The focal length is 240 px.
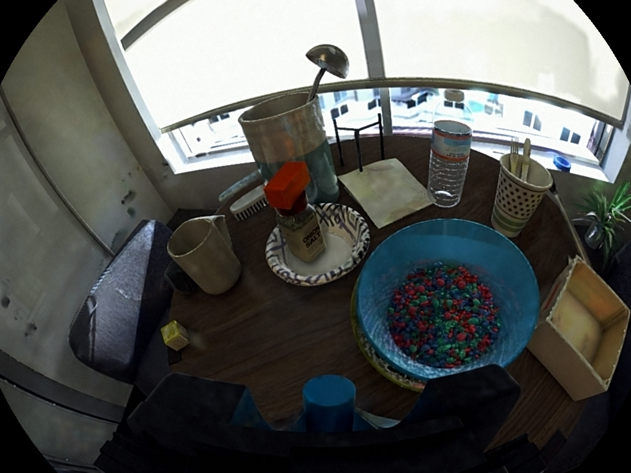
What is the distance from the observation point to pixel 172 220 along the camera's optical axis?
56.80 inches

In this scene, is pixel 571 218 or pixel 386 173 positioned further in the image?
pixel 571 218

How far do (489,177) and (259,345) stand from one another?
0.53 m

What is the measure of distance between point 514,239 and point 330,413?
15.02 inches

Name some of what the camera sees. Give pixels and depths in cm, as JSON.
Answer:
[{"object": "ladle", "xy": [324, 58], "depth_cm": 24.0}, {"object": "wooden box", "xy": [555, 339], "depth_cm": 14.7}, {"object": "blue bowl", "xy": [388, 274], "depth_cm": 25.2}, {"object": "beige mug", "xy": [206, 255], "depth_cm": 29.8}]

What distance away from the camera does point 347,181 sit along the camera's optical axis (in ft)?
1.45

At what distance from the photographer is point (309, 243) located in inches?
12.93

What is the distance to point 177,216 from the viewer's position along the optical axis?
57.37 inches

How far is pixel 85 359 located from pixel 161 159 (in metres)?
1.22

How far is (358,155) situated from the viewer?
417mm

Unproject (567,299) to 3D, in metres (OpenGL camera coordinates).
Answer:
(0.361, -0.090, -0.200)

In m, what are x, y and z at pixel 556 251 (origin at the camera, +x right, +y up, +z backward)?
(0.400, -0.025, -0.256)

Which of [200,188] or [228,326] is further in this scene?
[200,188]

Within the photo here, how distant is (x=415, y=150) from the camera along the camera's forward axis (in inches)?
20.28

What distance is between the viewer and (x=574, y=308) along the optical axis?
187mm

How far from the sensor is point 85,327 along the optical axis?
2.478 feet

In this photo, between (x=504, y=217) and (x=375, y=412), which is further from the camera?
(x=504, y=217)

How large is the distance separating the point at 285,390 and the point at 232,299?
0.534ft
